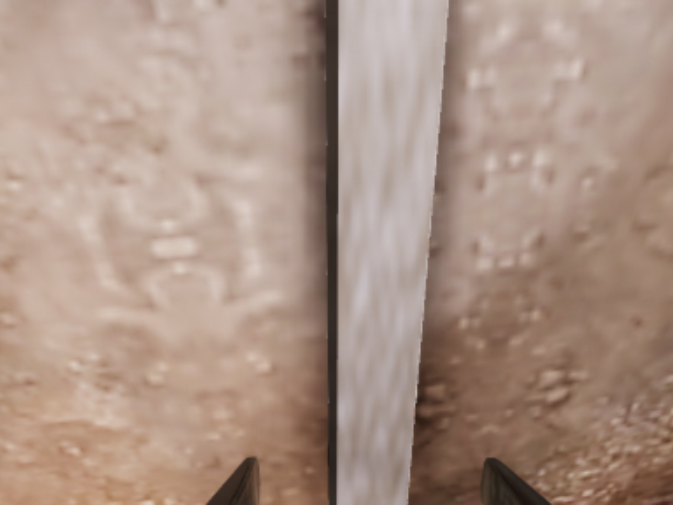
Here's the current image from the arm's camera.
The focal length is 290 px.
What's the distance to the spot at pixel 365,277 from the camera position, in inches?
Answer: 2.7
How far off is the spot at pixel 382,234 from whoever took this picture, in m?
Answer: 0.067
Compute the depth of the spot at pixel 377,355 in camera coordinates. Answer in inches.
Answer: 2.9
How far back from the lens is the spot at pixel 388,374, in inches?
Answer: 3.0
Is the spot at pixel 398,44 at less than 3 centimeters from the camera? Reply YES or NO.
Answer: NO.
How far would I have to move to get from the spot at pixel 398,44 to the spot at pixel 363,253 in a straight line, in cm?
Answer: 4.3
